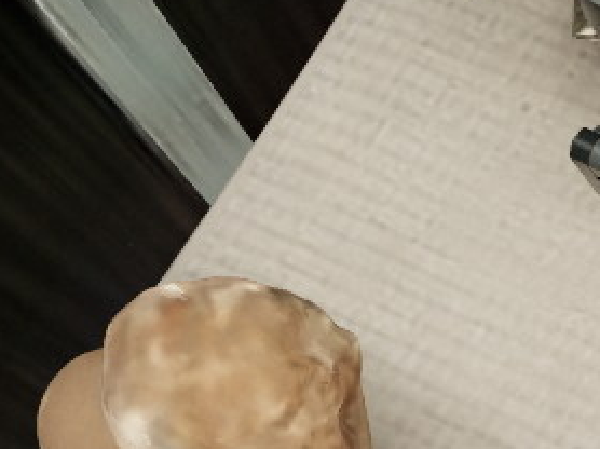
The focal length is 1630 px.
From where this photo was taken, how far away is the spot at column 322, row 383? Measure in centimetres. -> 56.1
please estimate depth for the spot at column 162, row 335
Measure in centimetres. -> 55.4
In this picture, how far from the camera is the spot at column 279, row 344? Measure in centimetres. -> 55.9
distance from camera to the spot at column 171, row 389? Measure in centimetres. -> 55.0
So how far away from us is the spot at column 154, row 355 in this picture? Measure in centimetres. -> 55.2
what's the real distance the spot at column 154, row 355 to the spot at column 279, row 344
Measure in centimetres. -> 4.2
